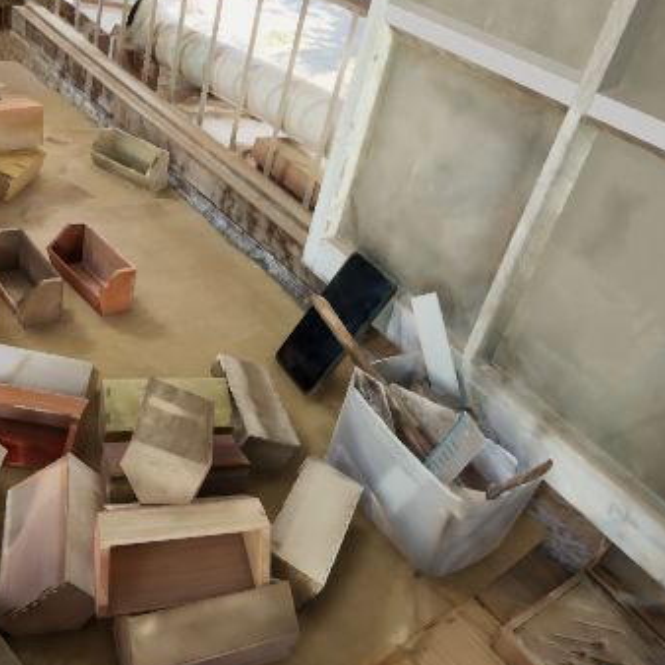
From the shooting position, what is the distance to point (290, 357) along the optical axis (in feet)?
2.73

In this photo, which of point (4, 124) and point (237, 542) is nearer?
point (237, 542)

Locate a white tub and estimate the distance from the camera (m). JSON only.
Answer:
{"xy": [469, 534], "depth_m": 0.607}

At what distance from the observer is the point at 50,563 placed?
1.659 ft

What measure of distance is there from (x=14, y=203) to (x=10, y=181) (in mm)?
38

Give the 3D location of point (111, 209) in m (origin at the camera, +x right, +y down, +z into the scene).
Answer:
(-0.337, -0.187, 1.056)

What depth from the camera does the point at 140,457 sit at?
0.53 m

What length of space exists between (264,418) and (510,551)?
10.89 inches

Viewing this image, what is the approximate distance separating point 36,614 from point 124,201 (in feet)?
2.37

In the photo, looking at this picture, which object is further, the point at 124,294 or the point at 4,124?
the point at 4,124

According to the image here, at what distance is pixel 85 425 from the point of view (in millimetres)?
674

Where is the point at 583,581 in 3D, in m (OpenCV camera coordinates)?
(0.235, 0.232, 0.669)

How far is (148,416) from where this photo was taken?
565mm

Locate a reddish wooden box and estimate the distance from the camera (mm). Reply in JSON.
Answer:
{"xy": [103, 280], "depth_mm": 885}

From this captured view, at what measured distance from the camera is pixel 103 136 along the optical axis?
1.14 metres

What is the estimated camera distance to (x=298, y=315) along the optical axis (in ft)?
3.09

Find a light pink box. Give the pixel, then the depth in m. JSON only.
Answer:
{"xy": [34, 559], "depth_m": 0.516}

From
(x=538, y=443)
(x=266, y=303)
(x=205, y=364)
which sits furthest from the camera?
(x=266, y=303)

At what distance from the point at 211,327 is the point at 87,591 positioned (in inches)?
16.57

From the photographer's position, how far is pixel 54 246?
869mm
